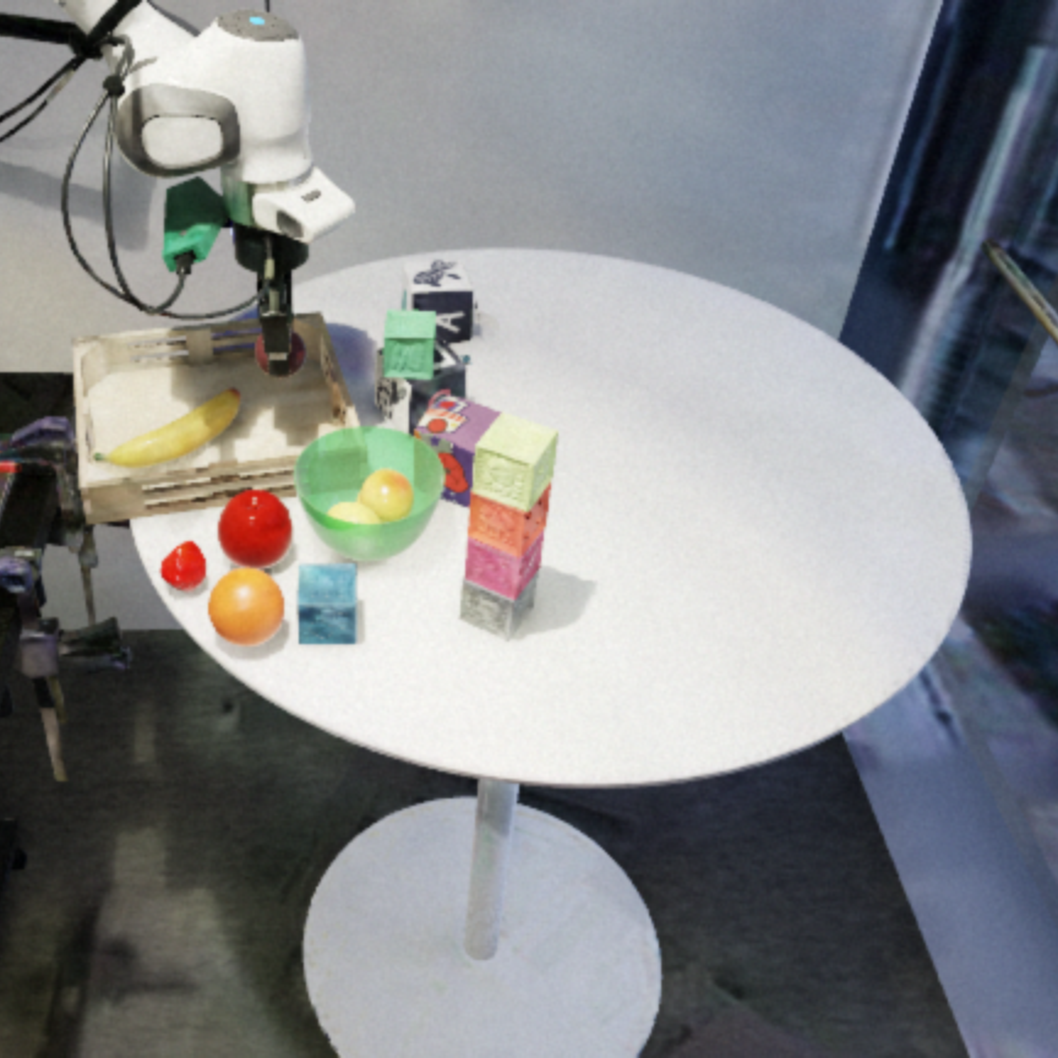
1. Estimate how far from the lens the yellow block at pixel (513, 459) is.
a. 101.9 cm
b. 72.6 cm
a
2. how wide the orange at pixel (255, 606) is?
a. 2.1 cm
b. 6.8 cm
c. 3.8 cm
b
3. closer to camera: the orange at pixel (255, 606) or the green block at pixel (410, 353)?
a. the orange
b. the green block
a
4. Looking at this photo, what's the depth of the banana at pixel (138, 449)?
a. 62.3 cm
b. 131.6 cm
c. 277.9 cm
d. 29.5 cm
b
